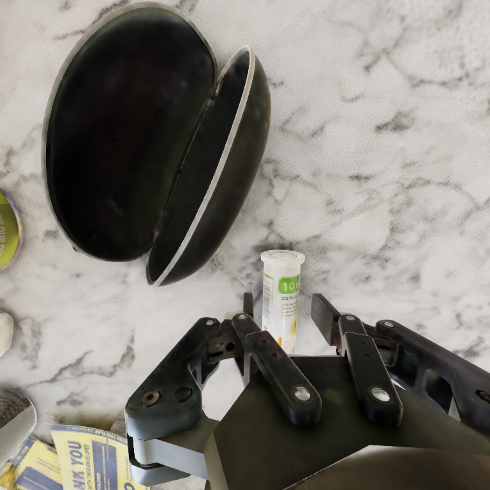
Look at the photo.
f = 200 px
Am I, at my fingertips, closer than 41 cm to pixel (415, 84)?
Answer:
Yes.
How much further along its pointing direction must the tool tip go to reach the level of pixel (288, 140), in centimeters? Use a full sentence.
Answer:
The forward offset of pixel (288, 140) from the gripper's fingertips along the gripper's pointing direction is 1.6 cm.
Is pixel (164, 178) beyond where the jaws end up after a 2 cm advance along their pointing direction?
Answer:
No.
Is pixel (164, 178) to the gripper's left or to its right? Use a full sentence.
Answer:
Compared with the jaws, pixel (164, 178) is off to the left.
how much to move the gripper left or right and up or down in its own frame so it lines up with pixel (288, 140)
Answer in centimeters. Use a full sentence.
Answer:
The alignment correction needed for pixel (288, 140) in the gripper frame is 0.5 cm to the right and 13.1 cm up.
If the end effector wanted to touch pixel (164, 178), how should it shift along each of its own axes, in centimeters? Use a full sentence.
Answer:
The TCP reaches pixel (164, 178) after a tool-frame translation of 9.3 cm to the left, 10.0 cm up and 0.9 cm forward.
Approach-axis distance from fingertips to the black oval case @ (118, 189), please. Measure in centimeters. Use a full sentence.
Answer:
Projected onto the approach axis, the distance from the fingertips to the black oval case @ (118, 189) comes to 0.6 cm.
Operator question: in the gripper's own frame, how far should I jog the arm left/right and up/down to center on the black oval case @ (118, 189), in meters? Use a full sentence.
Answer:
To line the gripper up with the black oval case @ (118, 189) in its own frame, it should move 0.128 m to the left and 0.091 m up.
